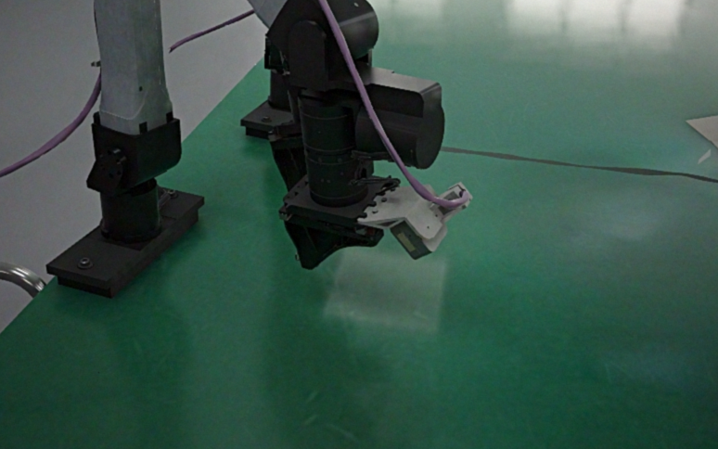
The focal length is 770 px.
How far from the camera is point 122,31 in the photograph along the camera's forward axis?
74.9 centimetres

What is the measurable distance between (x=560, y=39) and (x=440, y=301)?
47.72 inches

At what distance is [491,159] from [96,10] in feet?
2.182

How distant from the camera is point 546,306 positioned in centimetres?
87.2

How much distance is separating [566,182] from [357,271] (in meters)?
0.426

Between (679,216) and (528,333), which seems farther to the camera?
(679,216)

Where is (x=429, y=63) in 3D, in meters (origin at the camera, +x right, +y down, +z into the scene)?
(0.149, -0.342, 1.623)

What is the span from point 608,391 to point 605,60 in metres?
1.174

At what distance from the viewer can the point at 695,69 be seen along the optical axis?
5.717 ft

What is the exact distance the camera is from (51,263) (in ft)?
2.705

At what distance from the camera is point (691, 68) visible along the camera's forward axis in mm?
1747

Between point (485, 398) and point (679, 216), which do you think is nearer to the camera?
point (485, 398)

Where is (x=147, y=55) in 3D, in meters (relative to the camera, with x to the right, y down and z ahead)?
(-0.211, -0.168, 0.769)

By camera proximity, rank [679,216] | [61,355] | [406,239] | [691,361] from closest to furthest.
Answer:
[406,239], [61,355], [691,361], [679,216]

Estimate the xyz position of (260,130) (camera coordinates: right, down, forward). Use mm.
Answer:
(-156, -149, 1215)

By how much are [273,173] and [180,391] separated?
1.534 ft

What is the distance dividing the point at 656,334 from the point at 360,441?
374 mm

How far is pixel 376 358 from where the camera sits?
77.2 centimetres

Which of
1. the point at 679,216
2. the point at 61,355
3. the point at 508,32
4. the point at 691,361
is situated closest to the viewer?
the point at 61,355

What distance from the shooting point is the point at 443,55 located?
66.28 inches

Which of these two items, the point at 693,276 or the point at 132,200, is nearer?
the point at 132,200

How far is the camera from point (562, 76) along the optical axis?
5.307 feet

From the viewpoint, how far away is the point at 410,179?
598 millimetres
